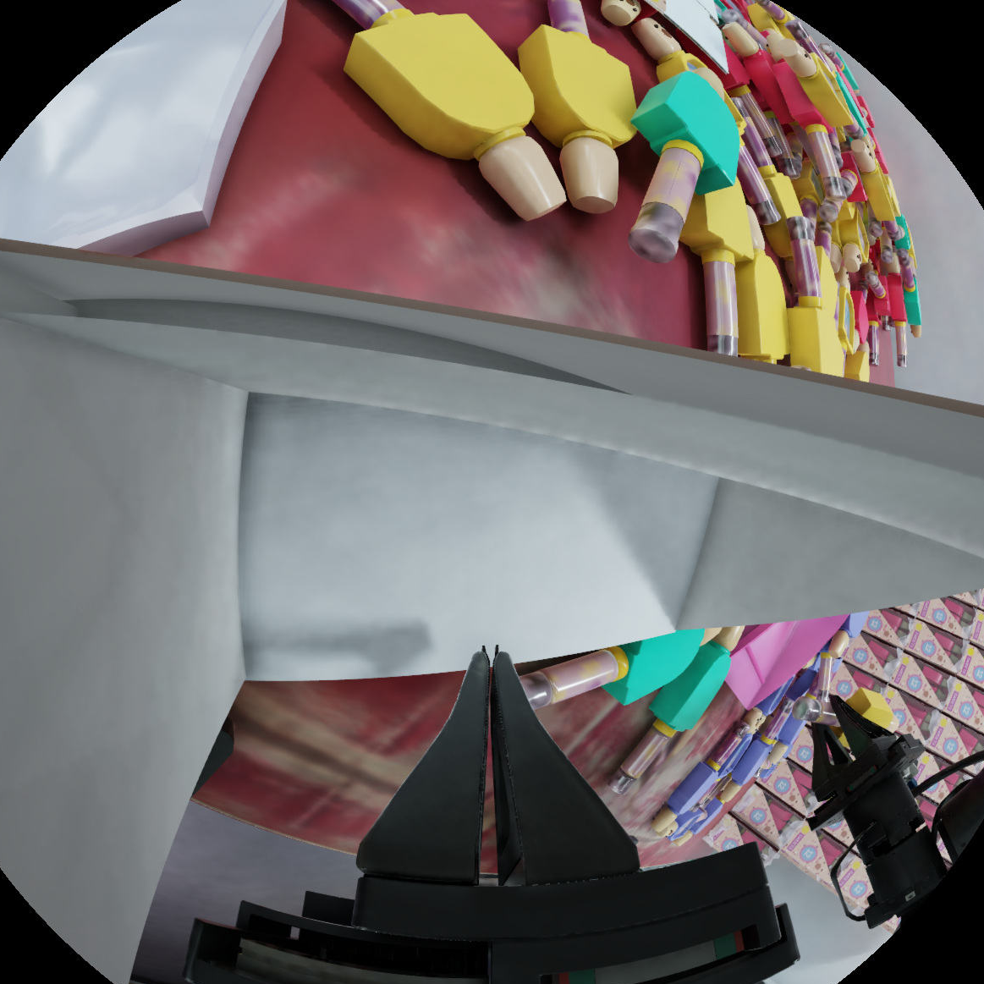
[request] Which way, and how far, should the hand shift sideways to be centered on the yellow toy at (601, 94)? In cm, please. Use a full sentence.
[reply] The left-right offset of the yellow toy at (601, 94) with respect to the end effector is 5.6 cm right.
[request] How far forward is the yellow toy at (601, 94), measured from the fingertips along where the gripper points? In cm, please. Use a full sentence.
[reply] Ignoring sideways offset, the yellow toy at (601, 94) is ahead of the fingertips along the approach axis by 12.0 cm.
[request] how much to nudge the hand left or right for the teal toy at (687, 151)
In cm, please. Use a full sentence.
[reply] The lateral offset of the teal toy at (687, 151) from the gripper fingertips is 9.4 cm right.
[request] Gripper fingertips — closer to point (265, 266) or point (524, 163)? Use a full sentence.
[reply] Of the two candidates, point (265, 266) and point (524, 163), the one nearest the TCP is point (265, 266).
